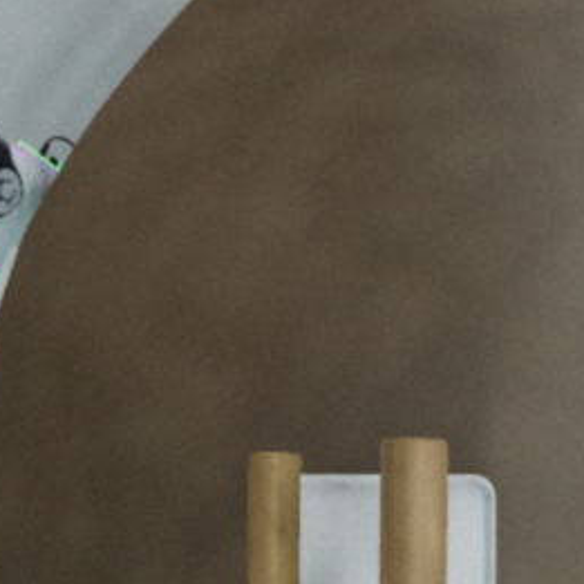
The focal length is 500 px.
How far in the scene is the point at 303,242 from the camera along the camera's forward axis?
0.341m

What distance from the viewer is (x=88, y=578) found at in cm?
30.5

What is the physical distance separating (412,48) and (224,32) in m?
0.184

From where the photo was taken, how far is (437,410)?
27.6 centimetres

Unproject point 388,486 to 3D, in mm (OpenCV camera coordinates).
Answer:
(20, 41, 98)

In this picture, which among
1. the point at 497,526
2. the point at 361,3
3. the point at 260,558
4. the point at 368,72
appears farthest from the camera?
the point at 361,3

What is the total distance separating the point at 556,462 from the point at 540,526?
40 millimetres

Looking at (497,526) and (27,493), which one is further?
(27,493)

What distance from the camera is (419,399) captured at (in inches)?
11.07

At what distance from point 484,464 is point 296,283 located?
0.164 m

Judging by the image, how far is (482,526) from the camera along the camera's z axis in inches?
7.76

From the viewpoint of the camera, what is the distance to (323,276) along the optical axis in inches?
12.90

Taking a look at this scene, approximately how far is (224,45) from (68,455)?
373mm

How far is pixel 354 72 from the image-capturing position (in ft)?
1.296

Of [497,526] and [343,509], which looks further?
[497,526]

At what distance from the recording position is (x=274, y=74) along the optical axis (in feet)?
1.366

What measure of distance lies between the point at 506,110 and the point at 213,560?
14.80 inches

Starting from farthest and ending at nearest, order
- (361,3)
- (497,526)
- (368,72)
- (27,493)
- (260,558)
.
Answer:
(361,3) → (368,72) → (27,493) → (497,526) → (260,558)

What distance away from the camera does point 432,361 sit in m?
0.287

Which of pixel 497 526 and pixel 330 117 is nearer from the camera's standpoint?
pixel 497 526

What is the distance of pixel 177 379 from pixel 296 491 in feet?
0.702

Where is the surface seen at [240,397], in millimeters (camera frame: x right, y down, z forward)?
(-33, 64, 314)

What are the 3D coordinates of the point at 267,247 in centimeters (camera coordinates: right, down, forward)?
(-1.7, -3.1, 34.8)
